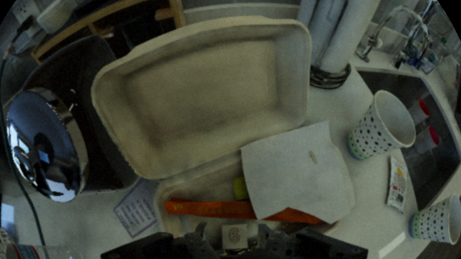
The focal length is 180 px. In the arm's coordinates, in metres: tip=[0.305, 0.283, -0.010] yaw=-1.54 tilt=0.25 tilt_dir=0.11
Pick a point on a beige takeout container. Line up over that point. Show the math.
Beige takeout container: at (256, 91)
Spot straight below the gripper: (232, 229)
Offset right in the picture: about 0.035 m
Offset up in the picture: about 0.174 m
Picture right, in the arm's axes = (cos(yaw), sin(yaw)) = (cos(-1.54), sin(-1.54)) = (0.031, -1.000)
Picture up, in the arm's axes = (-sin(yaw), cos(yaw)) = (1.000, 0.031)
Move = offset right * picture right + offset up * picture up = 0.035 * (0.031, -1.000) + 0.174 * (1.000, 0.031) = (0.175, -0.030) m
Goal = tip + move = (0.305, 0.283) + (0.175, -0.030) = (0.480, 0.253) m
Length of the move = sqrt(0.175^2 + (-0.030)^2) = 0.178 m
Lined up before the move (within 0.02 m)? 0.178 >= 0.02, so no
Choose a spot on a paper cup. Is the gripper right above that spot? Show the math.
Paper cup: at (396, 122)
Spot straight below the gripper: (232, 229)
Offset right in the picture: about 0.269 m
Offset up in the picture: about 0.124 m
Picture right, in the arm's axes = (cos(yaw), sin(yaw)) = (cos(-1.54), sin(-1.54)) = (0.031, -1.000)
Picture up, in the arm's axes = (-sin(yaw), cos(yaw)) = (1.000, 0.031)
Move = offset right * picture right + offset up * picture up = 0.269 * (0.031, -1.000) + 0.124 * (1.000, 0.031) = (0.132, -0.265) m
Goal = tip + move = (0.305, 0.283) + (0.132, -0.265) = (0.437, 0.018) m
Length of the move = sqrt(0.132^2 + (-0.265)^2) = 0.296 m
Lined up (within 0.02 m)? 0.296 >= 0.02, so no
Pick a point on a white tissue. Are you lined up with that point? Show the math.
White tissue: at (306, 187)
Spot straight below the gripper: (232, 229)
Offset right in the picture: about 0.097 m
Offset up in the picture: about 0.048 m
Picture right, in the arm's axes = (cos(yaw), sin(yaw)) = (cos(-1.54), sin(-1.54)) = (0.031, -1.000)
Picture up, in the arm's axes = (-sin(yaw), cos(yaw)) = (1.000, 0.031)
Move = offset right * picture right + offset up * picture up = 0.097 * (0.031, -1.000) + 0.048 * (1.000, 0.031) = (0.051, -0.096) m
Goal = tip + move = (0.305, 0.283) + (0.051, -0.096) = (0.356, 0.187) m
Length of the move = sqrt(0.051^2 + (-0.096)^2) = 0.109 m
Lined up (within 0.02 m)? 0.109 >= 0.02, so no
